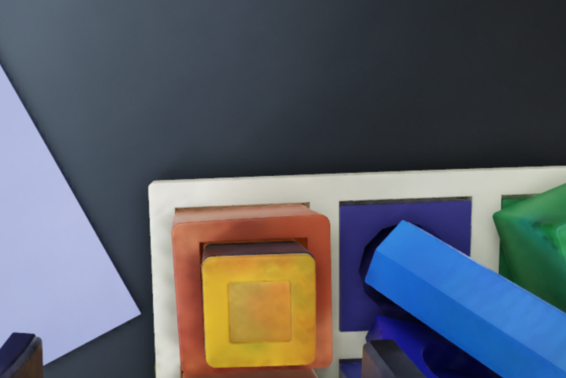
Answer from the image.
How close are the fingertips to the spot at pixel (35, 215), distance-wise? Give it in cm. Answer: 12.8 centimeters
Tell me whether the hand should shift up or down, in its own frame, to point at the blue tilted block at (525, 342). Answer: Down
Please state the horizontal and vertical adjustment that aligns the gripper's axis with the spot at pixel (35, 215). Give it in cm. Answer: Left: 7.2 centimeters, up: 2.2 centimeters
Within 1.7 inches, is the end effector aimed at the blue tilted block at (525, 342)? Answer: Nope
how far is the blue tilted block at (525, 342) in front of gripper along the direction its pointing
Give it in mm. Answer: 40 millimeters
